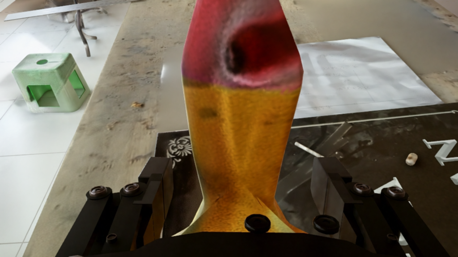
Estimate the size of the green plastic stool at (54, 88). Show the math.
Physical span ≈ 33.0 cm
Opposite edges: (36, 53), (66, 112)
Span in the image = √((66 − 36)² + (112 − 53)²) = 66 px
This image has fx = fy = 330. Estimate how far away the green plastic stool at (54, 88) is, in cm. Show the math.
Distance from the camera = focal length × physical span ÷ span in the image = 330 × 33.0 ÷ 66 = 165.0 cm
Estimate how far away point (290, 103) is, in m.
0.106
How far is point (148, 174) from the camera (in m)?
0.114
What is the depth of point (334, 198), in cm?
10.4
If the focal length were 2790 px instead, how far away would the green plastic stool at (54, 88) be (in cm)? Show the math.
Distance from the camera = focal length × physical span ÷ span in the image = 2790 × 33.0 ÷ 66 = 1395.0 cm
